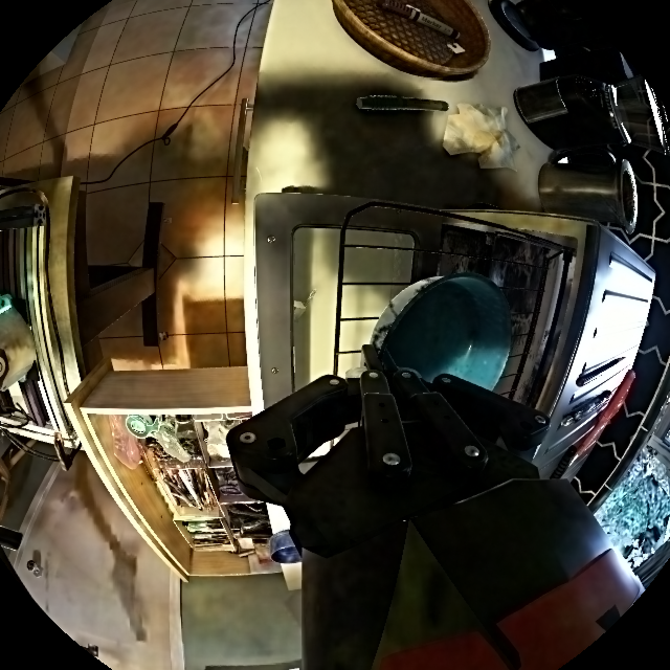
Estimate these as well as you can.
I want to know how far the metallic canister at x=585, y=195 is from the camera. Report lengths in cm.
Estimated at 28.5 centimetres.

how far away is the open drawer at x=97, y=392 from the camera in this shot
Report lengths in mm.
Looks like 405 millimetres.

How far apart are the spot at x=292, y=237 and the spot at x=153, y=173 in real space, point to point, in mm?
They're about 1162 millimetres apart.

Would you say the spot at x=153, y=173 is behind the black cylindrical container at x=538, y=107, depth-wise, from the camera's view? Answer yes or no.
Yes

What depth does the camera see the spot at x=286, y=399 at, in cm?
Close to 10.2 centimetres.

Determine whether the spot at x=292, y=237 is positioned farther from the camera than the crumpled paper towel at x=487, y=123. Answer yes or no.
No

